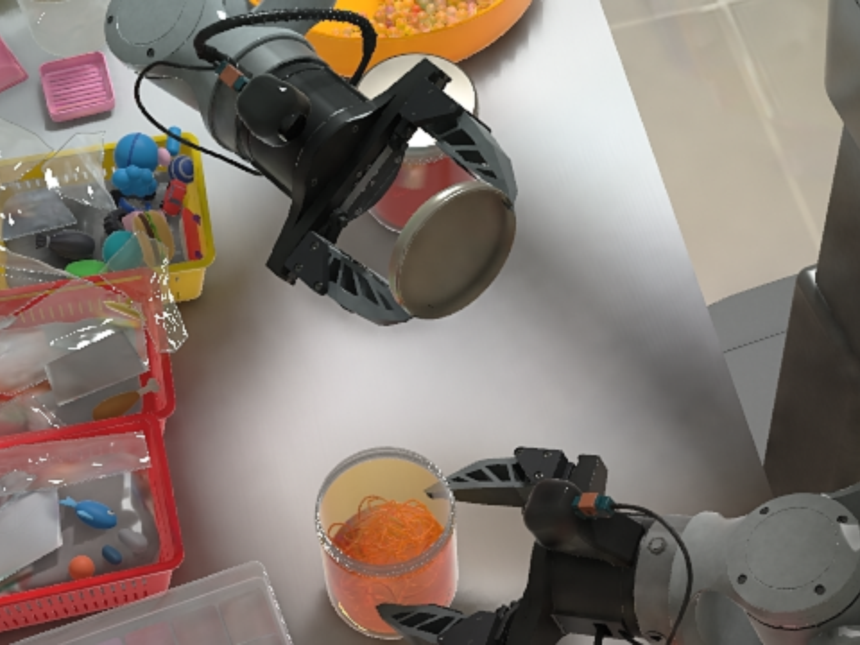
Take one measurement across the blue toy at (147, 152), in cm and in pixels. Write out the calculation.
Physical size ≈ 4.2 cm
Edges: (115, 149), (177, 155)
Apparent size = sqrt((177 - 115)^2 + (155 - 149)^2) = 62 px
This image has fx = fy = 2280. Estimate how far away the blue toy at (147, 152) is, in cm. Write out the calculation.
Distance from the camera = focal length * physical size / apparent size = 2280 * 4.2 / 62 = 154.5 cm
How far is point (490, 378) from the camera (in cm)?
151.1
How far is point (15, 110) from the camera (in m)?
1.644
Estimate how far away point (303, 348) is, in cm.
152.6
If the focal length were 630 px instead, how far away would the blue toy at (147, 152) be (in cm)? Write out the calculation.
Distance from the camera = focal length * physical size / apparent size = 630 * 4.2 / 62 = 42.7 cm
